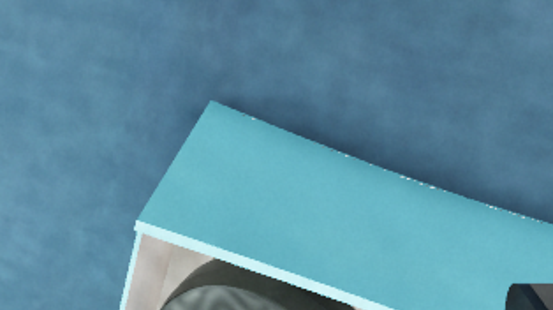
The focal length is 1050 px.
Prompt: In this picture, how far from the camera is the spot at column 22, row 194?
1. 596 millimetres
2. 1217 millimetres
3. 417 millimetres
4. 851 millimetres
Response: 3

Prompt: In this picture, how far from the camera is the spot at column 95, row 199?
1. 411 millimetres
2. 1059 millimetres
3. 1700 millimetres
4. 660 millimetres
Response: 1

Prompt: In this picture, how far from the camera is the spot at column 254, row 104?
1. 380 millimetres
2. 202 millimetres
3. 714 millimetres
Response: 1

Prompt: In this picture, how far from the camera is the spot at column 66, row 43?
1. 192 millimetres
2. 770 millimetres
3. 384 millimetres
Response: 3

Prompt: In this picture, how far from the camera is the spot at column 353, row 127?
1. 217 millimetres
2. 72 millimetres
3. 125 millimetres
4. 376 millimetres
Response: 4

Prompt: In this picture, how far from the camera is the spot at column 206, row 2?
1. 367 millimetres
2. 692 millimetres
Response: 1

